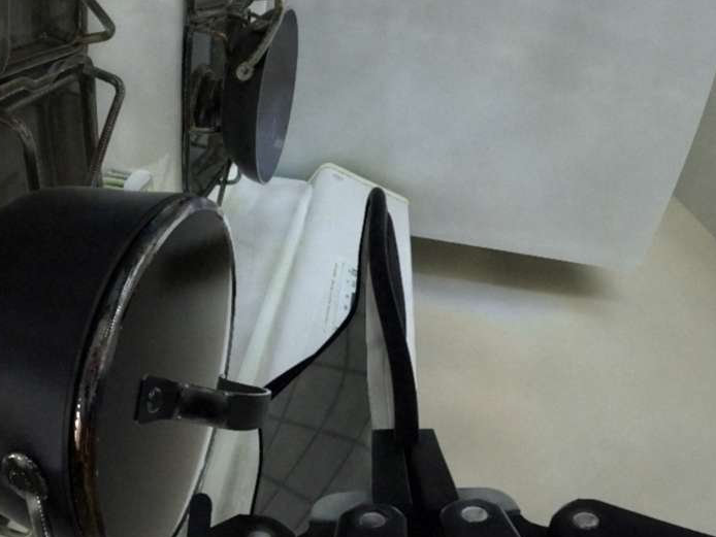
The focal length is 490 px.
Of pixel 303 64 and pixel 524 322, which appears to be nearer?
pixel 303 64

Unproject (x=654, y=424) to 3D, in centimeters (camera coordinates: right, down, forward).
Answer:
(53.1, 28.5, 74.1)

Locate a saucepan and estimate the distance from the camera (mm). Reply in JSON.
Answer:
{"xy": [44, 296], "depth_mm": 128}

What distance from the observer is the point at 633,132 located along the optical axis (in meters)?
0.746

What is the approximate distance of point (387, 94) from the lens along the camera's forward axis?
75.0 cm

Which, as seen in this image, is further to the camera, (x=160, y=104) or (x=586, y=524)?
(x=160, y=104)

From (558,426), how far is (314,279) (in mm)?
487

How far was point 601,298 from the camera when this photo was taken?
41.42 inches

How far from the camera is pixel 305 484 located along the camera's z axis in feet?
0.733

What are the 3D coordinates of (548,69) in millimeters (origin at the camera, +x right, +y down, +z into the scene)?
(308, -317, 703)

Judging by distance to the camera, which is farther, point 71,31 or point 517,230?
point 517,230

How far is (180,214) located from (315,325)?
0.325 metres

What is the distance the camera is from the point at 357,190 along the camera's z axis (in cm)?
75.9

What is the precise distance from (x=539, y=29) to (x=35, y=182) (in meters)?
0.725

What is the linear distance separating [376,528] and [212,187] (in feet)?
1.891

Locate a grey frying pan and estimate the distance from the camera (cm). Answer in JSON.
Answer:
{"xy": [260, 56], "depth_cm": 41.3}

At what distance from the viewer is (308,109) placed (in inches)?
30.40

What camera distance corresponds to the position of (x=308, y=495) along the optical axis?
216 millimetres

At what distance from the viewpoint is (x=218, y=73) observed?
1.962 ft
